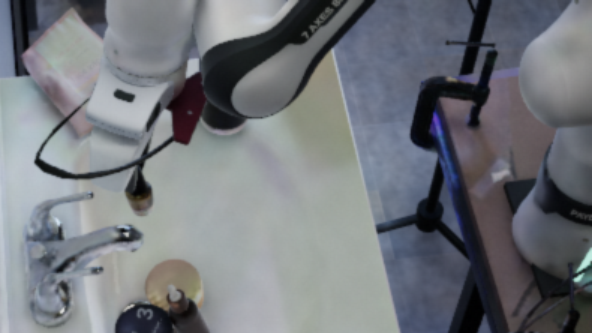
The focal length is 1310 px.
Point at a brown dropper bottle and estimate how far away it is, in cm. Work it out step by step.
Location: (189, 320)
Endpoints: (176, 331), (203, 318)
Size in pixels = √((203 − 176)² + (331 − 318)²) = 30 px
Physical size ≈ 3.7 cm
Depth = focal length × physical size ÷ size in pixels = 1310 × 3.7 ÷ 30 = 161.6 cm
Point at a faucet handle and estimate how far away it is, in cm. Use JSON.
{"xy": [45, 296], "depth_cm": 148.6}
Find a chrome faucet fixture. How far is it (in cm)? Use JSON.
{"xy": [36, 228], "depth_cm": 154.4}
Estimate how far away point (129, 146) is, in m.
1.329
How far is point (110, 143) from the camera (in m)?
1.331
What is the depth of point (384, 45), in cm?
289.6
